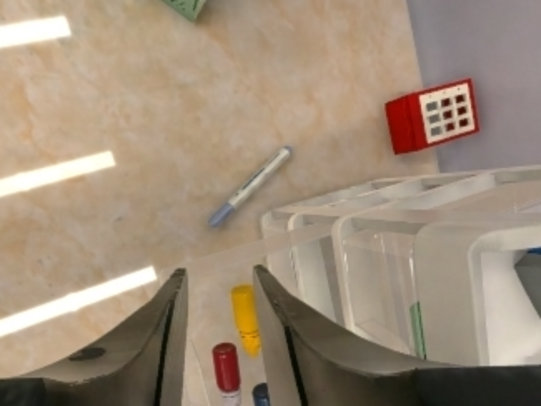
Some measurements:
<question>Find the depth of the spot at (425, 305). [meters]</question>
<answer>0.166 m</answer>
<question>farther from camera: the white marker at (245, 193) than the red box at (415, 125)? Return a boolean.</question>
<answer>false</answer>
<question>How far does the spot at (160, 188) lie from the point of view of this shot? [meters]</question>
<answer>0.300 m</answer>
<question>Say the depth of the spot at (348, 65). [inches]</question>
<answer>15.6 in</answer>
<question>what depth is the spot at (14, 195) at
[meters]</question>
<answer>0.242 m</answer>
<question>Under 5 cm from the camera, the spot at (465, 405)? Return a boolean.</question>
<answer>true</answer>
